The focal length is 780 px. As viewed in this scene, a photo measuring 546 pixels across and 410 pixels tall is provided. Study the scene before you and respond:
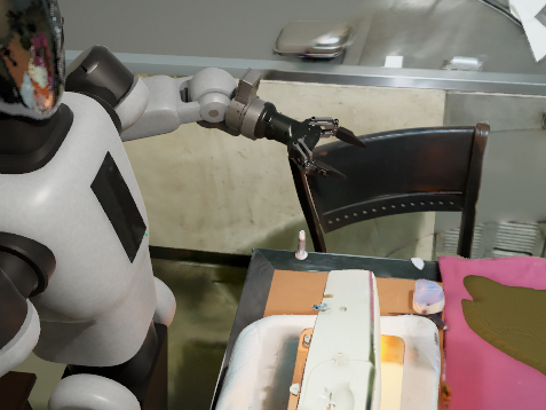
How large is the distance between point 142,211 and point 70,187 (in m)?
0.18

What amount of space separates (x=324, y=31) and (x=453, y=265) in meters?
0.82

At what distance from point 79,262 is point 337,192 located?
0.83 metres

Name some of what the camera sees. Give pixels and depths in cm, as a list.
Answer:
- metallic tin (302, 42): 206.0 cm

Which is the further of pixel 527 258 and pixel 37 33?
pixel 527 258

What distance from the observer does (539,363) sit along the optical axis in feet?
4.42

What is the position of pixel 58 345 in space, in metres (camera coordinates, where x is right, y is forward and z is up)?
(-0.314, 1.151, -0.206)

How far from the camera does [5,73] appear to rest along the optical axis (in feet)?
2.80

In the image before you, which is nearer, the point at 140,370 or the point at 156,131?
the point at 140,370

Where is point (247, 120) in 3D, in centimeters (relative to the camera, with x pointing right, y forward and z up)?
(-4.5, 141.0, 15.1)

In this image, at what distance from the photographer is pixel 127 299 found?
111.2 centimetres

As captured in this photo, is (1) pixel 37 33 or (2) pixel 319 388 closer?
(1) pixel 37 33

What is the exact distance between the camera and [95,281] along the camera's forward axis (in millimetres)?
1023

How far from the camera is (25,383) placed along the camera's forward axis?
1834 millimetres

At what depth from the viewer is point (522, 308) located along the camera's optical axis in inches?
56.42

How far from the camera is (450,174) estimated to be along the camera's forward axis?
5.633 feet

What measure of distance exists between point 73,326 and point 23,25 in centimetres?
45.2

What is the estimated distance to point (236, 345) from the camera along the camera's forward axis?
1.42 m
